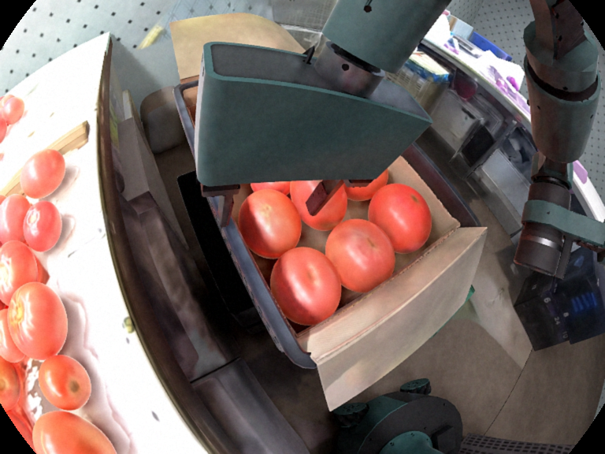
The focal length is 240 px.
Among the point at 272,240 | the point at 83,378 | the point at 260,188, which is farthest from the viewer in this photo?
the point at 260,188

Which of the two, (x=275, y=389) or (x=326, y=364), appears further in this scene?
(x=275, y=389)

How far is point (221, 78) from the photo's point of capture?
3.07 inches

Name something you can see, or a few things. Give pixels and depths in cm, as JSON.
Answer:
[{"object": "tomato", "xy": [300, 284], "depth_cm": 25.9}, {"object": "plastic crate", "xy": [247, 269], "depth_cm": 21.4}]

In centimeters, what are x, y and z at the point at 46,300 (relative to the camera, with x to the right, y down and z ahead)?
(-26.4, 7.6, 13.8)

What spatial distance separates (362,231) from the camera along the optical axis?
0.984 ft

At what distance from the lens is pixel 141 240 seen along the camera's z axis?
508 mm

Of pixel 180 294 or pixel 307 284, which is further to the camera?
pixel 180 294

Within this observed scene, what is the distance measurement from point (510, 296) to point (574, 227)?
1677mm

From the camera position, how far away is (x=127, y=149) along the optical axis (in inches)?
27.71

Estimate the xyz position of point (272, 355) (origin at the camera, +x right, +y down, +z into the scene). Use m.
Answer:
(-0.123, 0.534, 0.904)

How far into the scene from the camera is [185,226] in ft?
3.647

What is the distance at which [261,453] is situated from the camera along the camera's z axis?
0.238 metres

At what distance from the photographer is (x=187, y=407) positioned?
185mm

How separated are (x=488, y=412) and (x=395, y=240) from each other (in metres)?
1.538

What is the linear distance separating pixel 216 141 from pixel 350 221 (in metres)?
0.243

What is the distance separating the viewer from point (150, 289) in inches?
15.92

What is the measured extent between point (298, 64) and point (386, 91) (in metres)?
0.065
